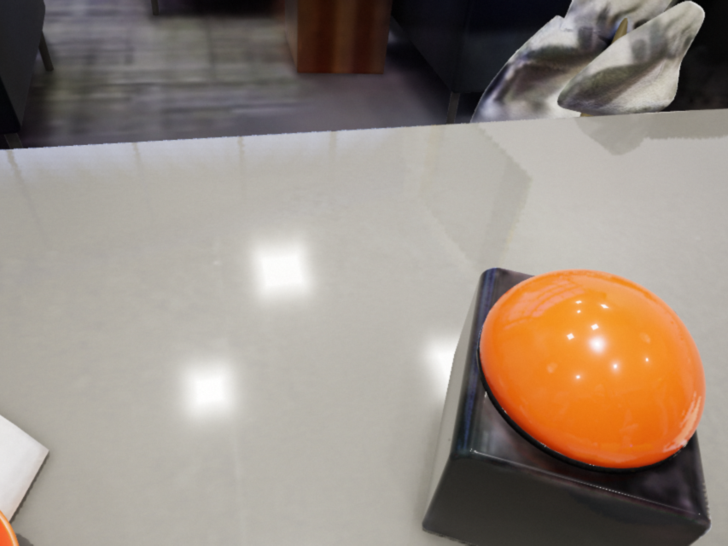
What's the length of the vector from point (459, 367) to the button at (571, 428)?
The distance is about 0.076 meters.
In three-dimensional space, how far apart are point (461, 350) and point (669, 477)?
That's roughly 0.107 meters.
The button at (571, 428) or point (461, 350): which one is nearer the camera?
It's the button at (571, 428).
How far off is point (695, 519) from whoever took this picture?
Somewhere near 0.203 meters.
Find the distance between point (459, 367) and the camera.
0.275 meters, roughly.
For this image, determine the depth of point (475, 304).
The camera is 0.275 meters from point (475, 304).
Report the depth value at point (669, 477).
It's 0.211 meters away.
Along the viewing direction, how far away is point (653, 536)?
Looks like 0.218 meters.
